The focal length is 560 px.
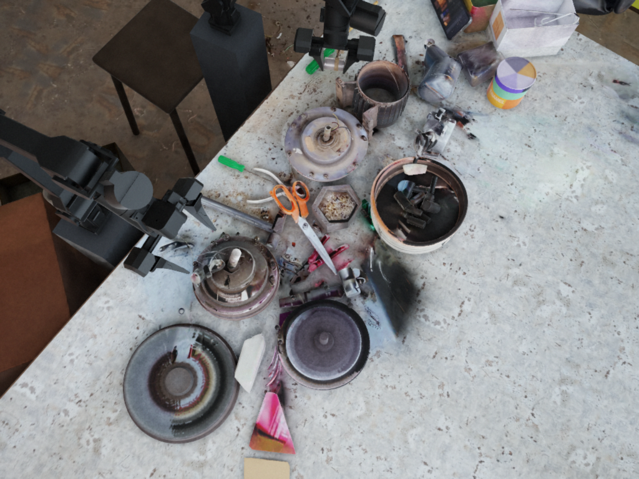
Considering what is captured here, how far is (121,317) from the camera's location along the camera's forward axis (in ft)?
4.065

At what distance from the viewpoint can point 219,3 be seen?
1.344 m

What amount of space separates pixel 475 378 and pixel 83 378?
83.8 cm

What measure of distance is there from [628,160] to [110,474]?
4.497 feet

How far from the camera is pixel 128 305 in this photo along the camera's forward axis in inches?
49.09

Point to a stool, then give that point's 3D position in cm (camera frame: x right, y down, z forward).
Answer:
(148, 70), at (-56.1, -55.5, 183.4)

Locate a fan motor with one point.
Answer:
[328, 345]

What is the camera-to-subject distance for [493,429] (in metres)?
1.167

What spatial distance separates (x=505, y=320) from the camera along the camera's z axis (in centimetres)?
123.8

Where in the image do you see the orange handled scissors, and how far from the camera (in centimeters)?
(309, 231), 127.5 centimeters

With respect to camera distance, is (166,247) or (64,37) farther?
(64,37)

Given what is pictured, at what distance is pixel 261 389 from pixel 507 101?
89.6 cm

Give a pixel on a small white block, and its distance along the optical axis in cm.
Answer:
(250, 356), 117.3 cm

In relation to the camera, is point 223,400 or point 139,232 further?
point 139,232

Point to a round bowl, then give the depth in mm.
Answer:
(419, 199), 1260 mm

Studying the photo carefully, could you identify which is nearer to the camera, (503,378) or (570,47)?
(503,378)

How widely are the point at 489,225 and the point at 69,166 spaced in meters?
0.906

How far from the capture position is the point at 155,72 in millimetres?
1832

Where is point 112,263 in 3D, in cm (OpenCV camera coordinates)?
(-49.6, 5.8, 134.2)

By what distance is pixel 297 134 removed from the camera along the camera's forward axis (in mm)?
1318

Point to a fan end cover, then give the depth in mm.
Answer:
[177,400], 1153 mm

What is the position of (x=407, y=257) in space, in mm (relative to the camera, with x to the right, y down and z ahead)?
(201, 42, 1283)

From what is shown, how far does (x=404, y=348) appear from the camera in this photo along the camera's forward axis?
121.8 centimetres
